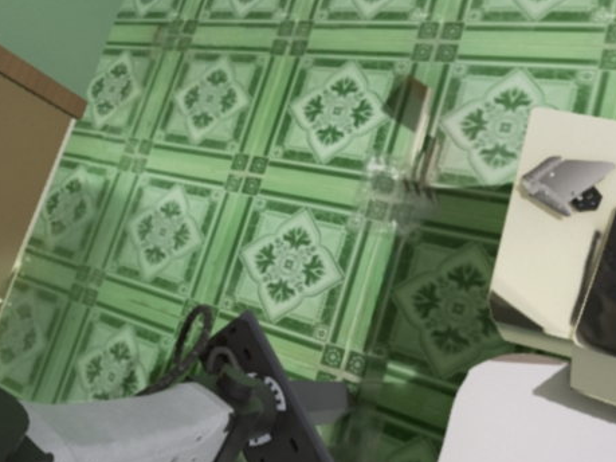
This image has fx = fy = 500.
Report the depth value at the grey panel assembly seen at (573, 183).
51.2cm.
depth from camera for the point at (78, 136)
122.2cm.
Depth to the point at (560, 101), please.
78.5cm.
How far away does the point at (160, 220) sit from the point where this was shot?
104.4cm.
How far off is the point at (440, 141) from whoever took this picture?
84.6cm.
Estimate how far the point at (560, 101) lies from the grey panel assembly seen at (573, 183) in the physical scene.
33.7cm.
